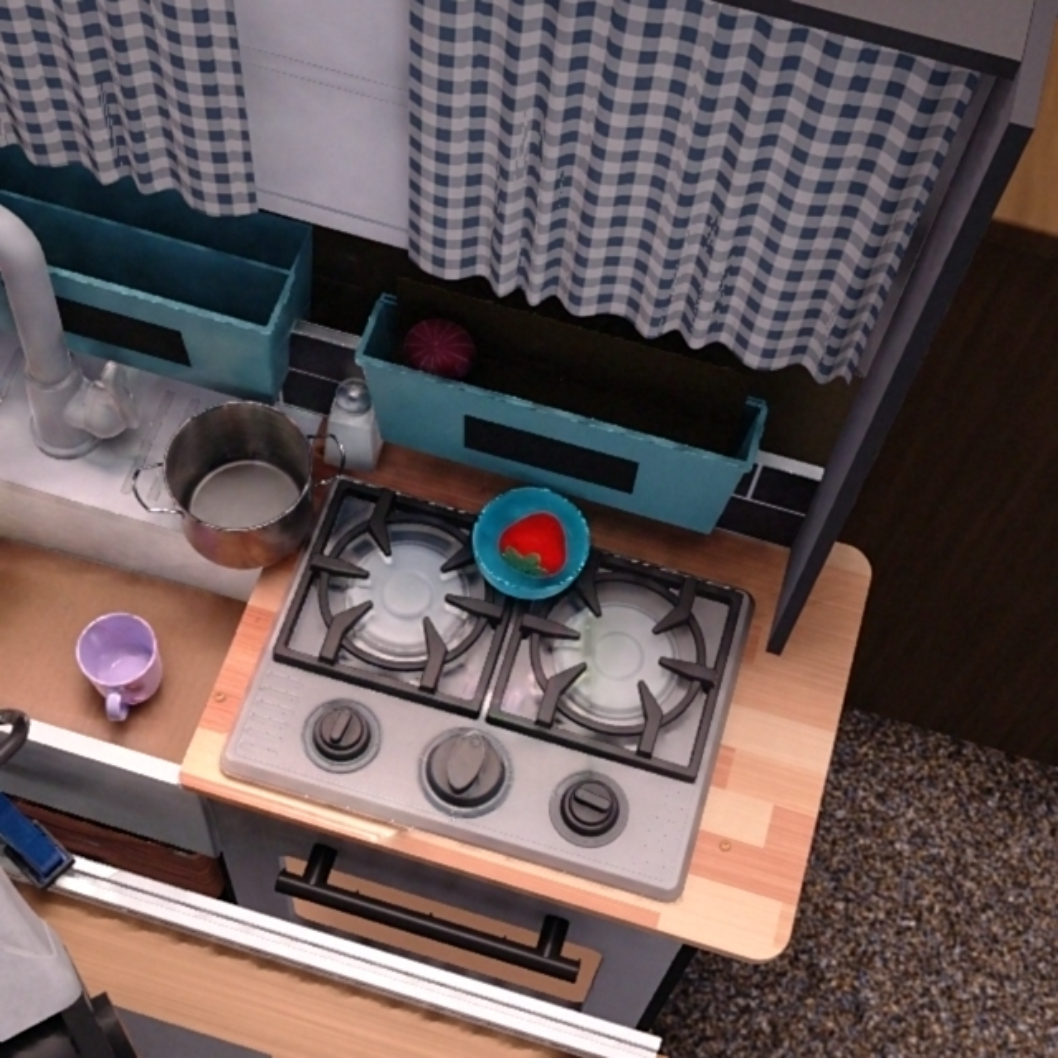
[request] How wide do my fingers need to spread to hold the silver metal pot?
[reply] 105 mm
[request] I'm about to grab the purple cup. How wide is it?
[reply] 48 mm
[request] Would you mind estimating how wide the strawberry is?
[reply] 42 mm
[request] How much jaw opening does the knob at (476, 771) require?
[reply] 47 mm
